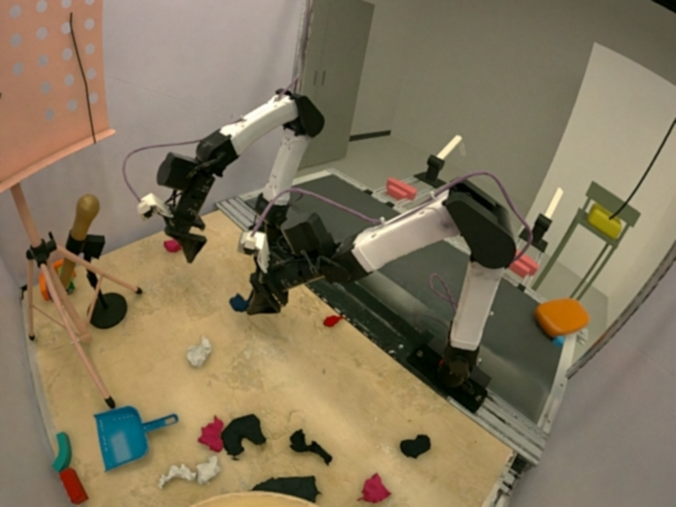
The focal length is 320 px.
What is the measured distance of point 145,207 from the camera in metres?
0.55

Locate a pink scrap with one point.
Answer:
[371, 490]

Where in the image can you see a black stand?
(83, 240)

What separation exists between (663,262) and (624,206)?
1.24m

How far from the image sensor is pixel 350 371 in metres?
0.64

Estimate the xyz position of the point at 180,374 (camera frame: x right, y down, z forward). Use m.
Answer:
(-0.320, 0.245, 0.556)

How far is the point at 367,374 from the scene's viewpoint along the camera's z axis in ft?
2.10

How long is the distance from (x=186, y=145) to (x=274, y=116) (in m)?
0.37

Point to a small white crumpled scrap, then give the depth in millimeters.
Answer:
(174, 471), 397 millimeters

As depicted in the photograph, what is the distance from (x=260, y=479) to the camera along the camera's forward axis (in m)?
0.43

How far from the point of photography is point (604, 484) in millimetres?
244

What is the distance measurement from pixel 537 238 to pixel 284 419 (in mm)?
1232

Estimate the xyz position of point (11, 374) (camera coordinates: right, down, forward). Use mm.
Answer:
(-638, 236, 348)

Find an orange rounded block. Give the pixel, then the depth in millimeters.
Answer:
(576, 319), 782 millimeters

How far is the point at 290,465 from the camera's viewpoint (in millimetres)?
464

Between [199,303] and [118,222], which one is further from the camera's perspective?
[118,222]

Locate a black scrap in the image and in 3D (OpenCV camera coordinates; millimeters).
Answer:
[232, 448], at (-182, 338, 458)

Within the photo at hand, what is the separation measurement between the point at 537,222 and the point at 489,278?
3.197 feet

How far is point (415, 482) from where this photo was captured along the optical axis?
460 millimetres

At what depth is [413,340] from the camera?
72.1 centimetres

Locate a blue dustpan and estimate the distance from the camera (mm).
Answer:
(117, 424), 434 mm

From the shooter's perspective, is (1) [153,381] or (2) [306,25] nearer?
(1) [153,381]

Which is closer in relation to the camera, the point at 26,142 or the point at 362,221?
the point at 26,142
